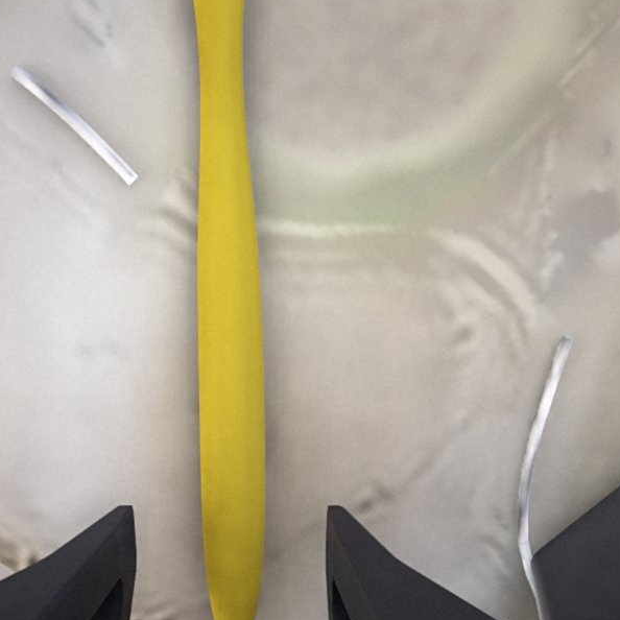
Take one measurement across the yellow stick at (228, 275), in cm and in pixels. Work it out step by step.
True size ~ 1.1 cm
Edges: (197, 276), (259, 275)
Apparent size = sqrt((259 - 197)**2 + (276 - 275)**2) = 62 px
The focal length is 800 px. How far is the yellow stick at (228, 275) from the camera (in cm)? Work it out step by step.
Depth = focal length * true size / apparent size = 800 * 1.1 / 62 = 14.2 cm
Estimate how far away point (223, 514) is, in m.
0.15
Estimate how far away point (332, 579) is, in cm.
14.3
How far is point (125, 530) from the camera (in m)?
0.15
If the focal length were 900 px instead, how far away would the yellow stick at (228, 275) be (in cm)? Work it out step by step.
Depth = focal length * true size / apparent size = 900 * 1.1 / 62 = 16.0 cm
